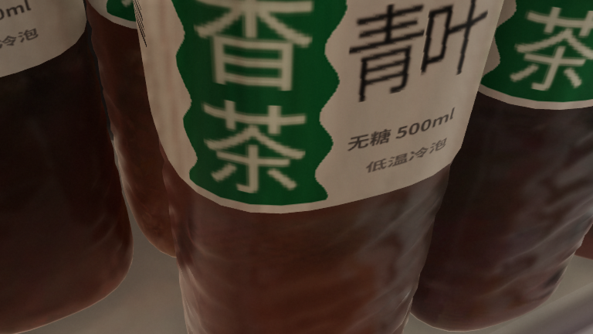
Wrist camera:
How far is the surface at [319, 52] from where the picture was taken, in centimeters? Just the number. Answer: 8.2
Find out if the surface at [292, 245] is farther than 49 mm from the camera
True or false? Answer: true
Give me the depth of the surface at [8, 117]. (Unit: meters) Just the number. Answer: 0.134
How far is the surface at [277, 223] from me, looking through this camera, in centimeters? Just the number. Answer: 10.5
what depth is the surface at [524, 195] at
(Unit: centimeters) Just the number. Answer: 14.6
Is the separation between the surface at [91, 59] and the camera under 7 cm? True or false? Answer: false
